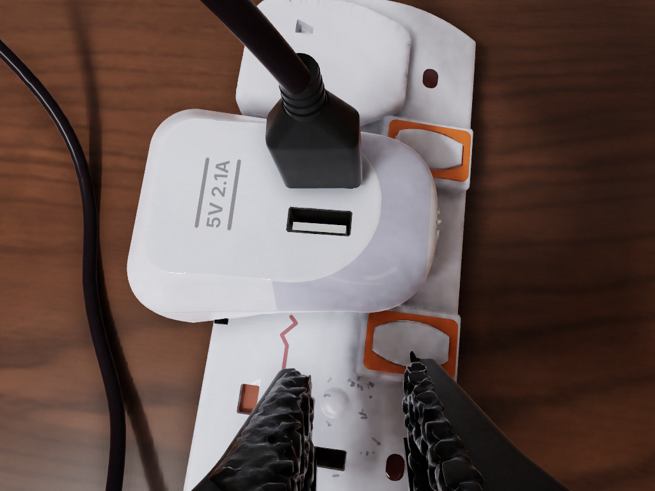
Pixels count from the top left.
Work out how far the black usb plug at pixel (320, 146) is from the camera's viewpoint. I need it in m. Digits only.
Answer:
0.081
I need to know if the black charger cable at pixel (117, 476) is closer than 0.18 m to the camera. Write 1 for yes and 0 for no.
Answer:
1
